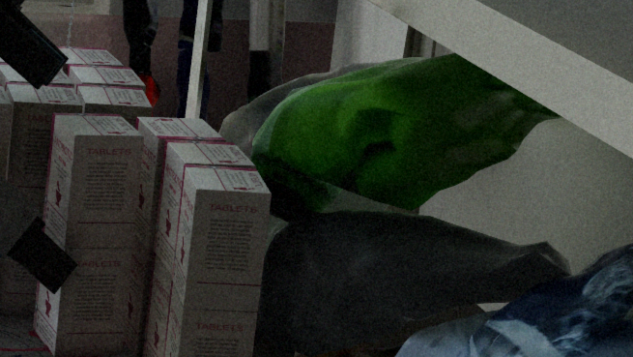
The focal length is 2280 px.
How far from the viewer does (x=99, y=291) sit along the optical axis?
6.081 ft

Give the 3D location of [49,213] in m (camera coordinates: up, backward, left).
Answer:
(-0.029, -1.872, 0.219)

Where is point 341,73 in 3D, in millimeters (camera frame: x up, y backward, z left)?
(100, -2154, -24)

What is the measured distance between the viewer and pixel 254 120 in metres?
2.184

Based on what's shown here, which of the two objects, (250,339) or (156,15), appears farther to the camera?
(156,15)

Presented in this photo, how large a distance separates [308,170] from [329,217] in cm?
5.4

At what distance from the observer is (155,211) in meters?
1.844

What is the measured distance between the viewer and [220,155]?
5.904 ft

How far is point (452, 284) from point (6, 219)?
0.351 meters

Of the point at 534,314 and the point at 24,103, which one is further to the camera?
the point at 24,103

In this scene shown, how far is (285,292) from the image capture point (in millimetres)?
1937

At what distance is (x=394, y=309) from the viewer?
1.805m

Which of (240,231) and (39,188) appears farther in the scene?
(39,188)

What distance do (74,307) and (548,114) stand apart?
1.377 feet

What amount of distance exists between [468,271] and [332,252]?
5.68 inches

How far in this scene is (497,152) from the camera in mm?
1853

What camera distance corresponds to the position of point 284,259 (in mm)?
1954
